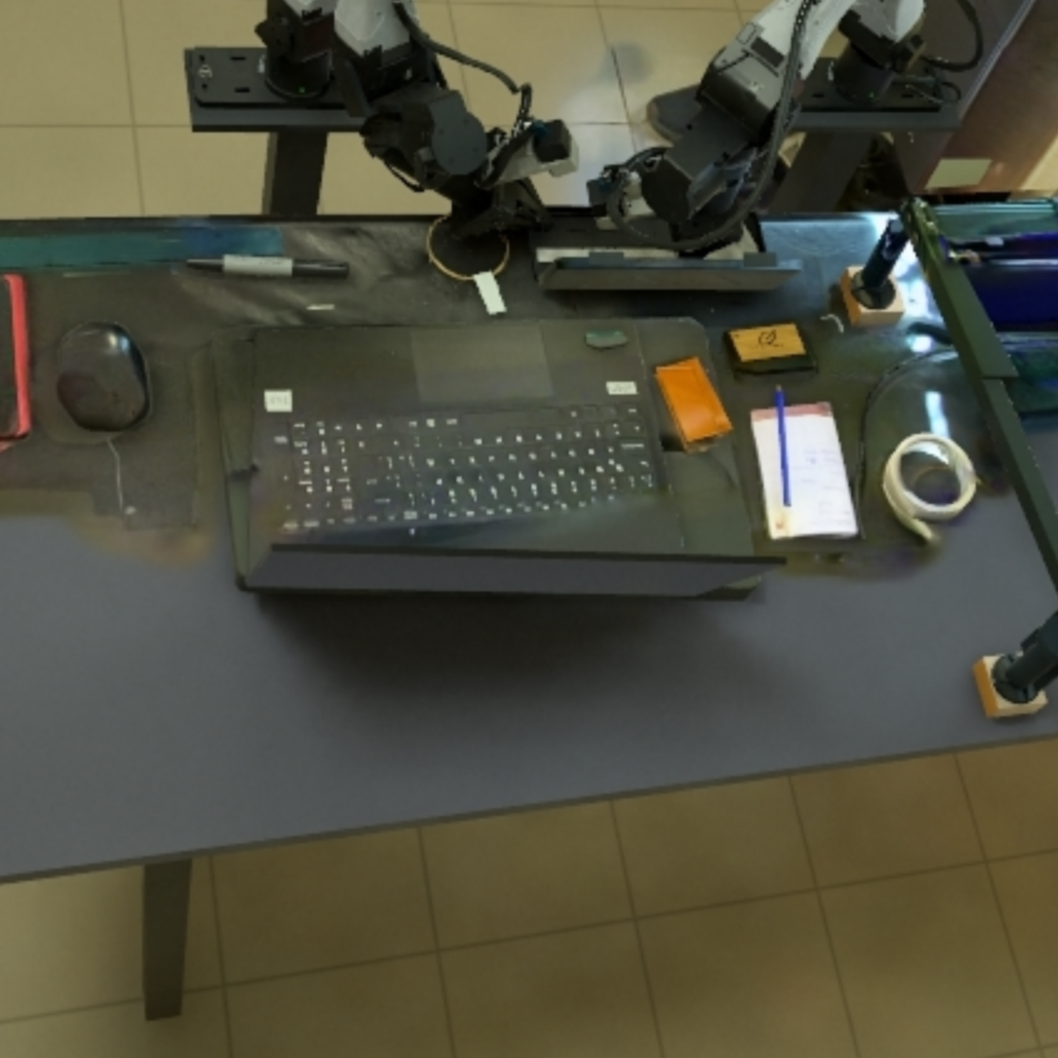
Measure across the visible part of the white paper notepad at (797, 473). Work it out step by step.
Physical size ≈ 9.2 cm
Opposite edges: (756, 479), (845, 467)
Apparent size = √((845 − 756)² + (479 − 467)²) = 90 px
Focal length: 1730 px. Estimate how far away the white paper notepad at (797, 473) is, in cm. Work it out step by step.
Distance = focal length × physical size / apparent size = 1730 × 9.2 / 90 = 176.8 cm
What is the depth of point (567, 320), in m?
1.664
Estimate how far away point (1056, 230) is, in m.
1.692
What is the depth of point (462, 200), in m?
1.652
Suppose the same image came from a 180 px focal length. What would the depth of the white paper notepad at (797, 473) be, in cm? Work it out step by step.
Distance = focal length × physical size / apparent size = 180 × 9.2 / 90 = 18.4 cm
